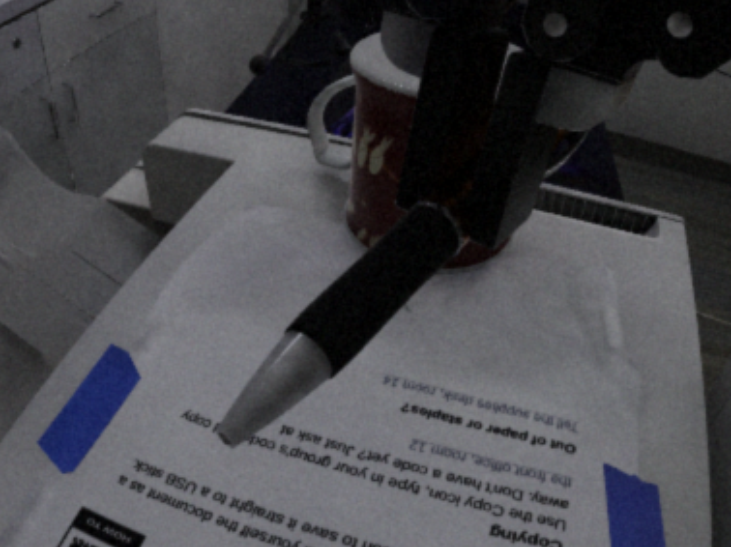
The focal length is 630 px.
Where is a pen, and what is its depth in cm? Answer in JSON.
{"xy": [399, 275], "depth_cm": 10.0}
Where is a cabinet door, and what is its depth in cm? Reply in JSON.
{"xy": [180, 24], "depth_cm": 165.8}
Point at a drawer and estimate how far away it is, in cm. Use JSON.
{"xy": [120, 0], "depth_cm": 135.3}
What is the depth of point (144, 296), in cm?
26.8
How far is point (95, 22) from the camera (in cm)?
128.7
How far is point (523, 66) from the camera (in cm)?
9.8
